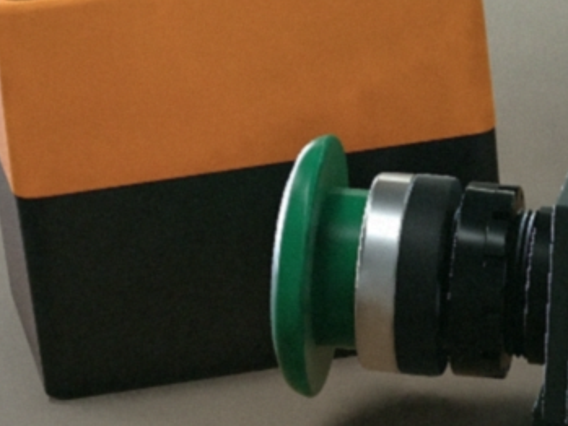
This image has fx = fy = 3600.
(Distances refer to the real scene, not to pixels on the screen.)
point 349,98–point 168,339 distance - 4.8 cm
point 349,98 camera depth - 56.5 cm
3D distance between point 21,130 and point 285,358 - 6.8 cm
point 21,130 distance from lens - 55.9 cm
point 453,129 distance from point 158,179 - 4.7 cm
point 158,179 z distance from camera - 56.4 cm
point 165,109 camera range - 56.1 cm
